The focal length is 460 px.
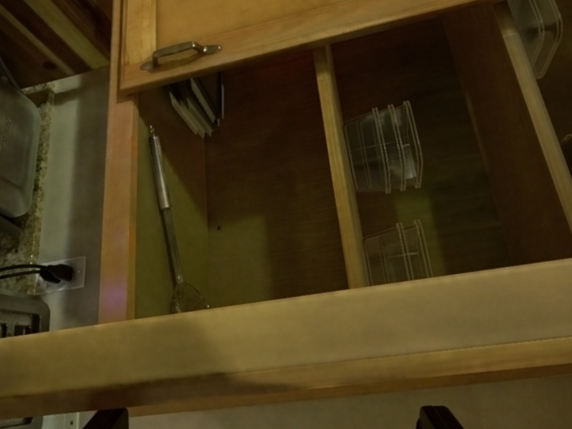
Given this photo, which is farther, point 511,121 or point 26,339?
point 511,121

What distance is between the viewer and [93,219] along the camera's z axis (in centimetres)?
101.5

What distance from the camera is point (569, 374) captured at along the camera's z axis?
45.2cm

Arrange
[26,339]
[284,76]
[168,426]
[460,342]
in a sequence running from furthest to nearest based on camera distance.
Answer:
1. [284,76]
2. [168,426]
3. [26,339]
4. [460,342]

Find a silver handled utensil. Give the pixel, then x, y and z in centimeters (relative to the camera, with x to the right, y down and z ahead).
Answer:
[156, 146], at (-20.6, -10.8, 72.7)

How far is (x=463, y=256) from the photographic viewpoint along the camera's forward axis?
2.613ft

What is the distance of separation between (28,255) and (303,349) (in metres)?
1.068

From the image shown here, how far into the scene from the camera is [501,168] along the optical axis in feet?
2.424

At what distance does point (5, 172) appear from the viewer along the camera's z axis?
0.895 meters

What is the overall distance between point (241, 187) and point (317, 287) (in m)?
0.264

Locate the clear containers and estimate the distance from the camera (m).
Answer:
(393,153), 0.672 m

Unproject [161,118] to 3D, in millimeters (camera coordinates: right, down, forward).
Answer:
(-219, -169, 803)

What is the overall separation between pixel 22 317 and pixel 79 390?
857 mm

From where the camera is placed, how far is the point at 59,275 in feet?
3.072

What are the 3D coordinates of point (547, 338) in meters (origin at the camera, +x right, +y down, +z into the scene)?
(0.049, 0.023, 0.086)

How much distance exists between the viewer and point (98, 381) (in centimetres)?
10.4

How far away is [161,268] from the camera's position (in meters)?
0.705

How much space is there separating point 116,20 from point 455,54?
635 millimetres

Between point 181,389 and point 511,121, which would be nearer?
point 181,389
